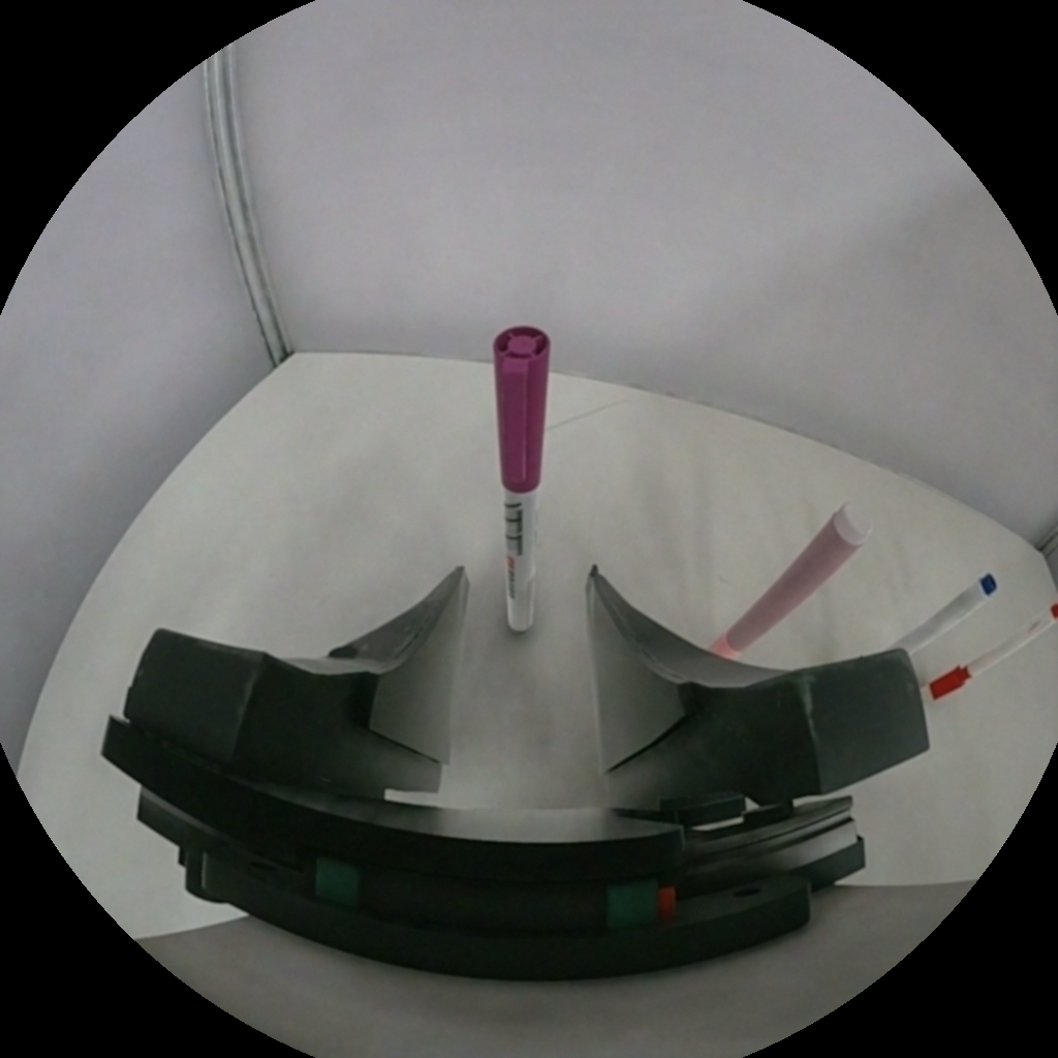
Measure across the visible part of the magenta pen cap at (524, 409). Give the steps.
True size ≈ 1.1 cm
Edge pixels: (495, 409), (546, 409)
Apparent size = 546 - 495 = 51 px
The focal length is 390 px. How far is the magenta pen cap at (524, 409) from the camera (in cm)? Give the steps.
Depth = focal length × true size / apparent size = 390 × 1.1 / 51 = 8.4 cm
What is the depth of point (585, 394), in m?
0.308
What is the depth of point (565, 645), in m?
0.181
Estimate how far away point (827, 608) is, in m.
0.190
